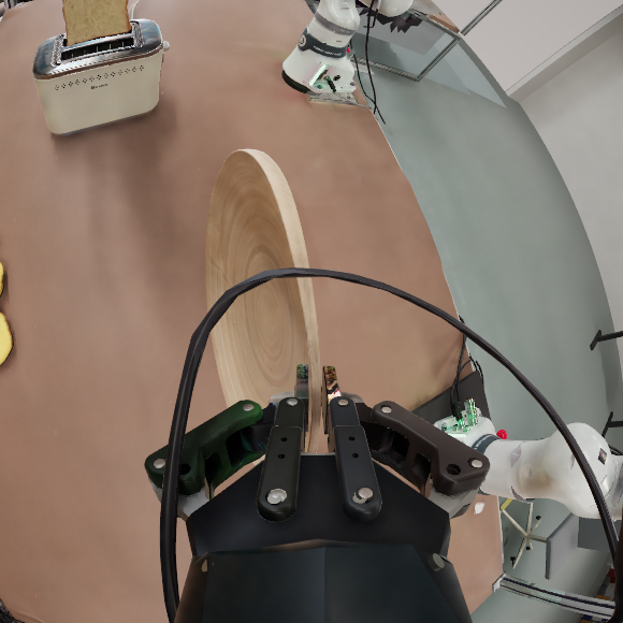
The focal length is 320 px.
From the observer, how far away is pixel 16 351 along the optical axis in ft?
1.176

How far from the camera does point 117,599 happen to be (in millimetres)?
317

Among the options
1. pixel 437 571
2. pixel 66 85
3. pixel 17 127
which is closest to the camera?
pixel 437 571

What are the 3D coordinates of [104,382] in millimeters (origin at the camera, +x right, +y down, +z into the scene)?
(-324, 113, 418)

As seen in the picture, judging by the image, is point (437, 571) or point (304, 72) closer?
point (437, 571)

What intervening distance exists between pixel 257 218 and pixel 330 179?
1.561 ft

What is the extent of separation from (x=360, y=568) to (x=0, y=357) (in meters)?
0.577

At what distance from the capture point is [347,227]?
2.196 ft

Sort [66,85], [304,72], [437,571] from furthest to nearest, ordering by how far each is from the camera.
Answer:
[304,72], [66,85], [437,571]

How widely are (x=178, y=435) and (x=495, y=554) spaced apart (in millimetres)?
1104

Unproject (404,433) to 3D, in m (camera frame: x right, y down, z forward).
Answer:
(0.038, 0.050, 0.121)

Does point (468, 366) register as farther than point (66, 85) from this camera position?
Yes

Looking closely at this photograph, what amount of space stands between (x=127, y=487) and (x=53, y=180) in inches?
22.17

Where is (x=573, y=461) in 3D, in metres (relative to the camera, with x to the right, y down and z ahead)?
(0.338, 0.196, 0.282)

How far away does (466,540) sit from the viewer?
2.068 ft

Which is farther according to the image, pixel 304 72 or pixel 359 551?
pixel 304 72

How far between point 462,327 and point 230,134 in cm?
67.1

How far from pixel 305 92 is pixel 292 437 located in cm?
88.3

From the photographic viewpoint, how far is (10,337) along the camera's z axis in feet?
1.135

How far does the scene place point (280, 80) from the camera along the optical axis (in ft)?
2.307

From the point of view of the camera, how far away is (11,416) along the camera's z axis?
0.331m

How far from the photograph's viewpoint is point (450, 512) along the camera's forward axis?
0.285 ft

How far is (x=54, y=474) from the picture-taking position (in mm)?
344
